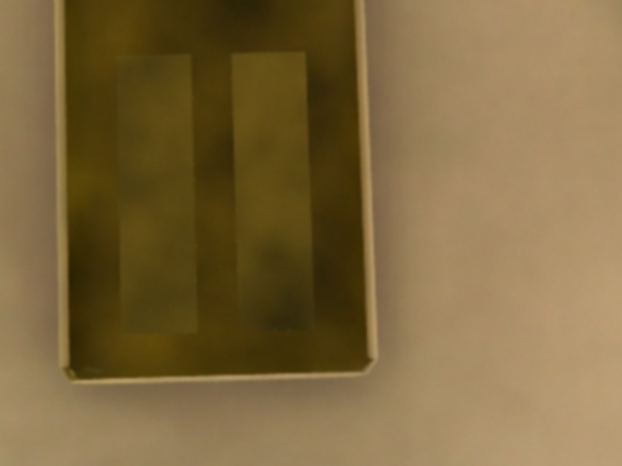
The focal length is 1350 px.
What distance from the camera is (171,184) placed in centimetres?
9.9

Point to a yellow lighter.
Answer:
[156, 260]

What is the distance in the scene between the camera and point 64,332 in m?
0.099

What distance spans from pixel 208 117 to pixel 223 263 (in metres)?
0.011

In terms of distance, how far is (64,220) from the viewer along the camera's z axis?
0.100 meters

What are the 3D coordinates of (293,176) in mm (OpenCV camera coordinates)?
(-1, -4, 99)

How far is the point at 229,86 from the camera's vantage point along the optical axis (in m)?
0.100

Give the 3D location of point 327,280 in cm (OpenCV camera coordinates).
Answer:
(0.1, 0.3, 9.9)

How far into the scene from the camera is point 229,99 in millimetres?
100

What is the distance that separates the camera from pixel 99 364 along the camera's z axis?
97mm

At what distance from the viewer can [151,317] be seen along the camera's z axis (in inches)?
3.83

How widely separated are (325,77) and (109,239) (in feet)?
0.066

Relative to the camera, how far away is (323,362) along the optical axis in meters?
0.098
